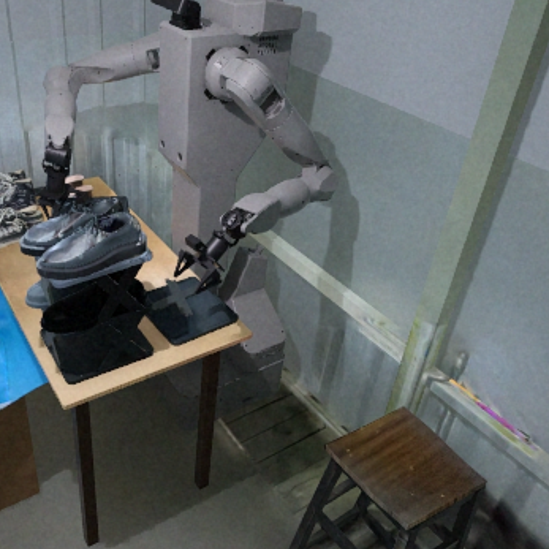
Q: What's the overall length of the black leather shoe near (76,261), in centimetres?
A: 28 cm.
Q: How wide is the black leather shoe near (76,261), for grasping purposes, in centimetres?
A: 12 cm.
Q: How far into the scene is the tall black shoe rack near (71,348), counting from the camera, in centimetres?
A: 170 cm.
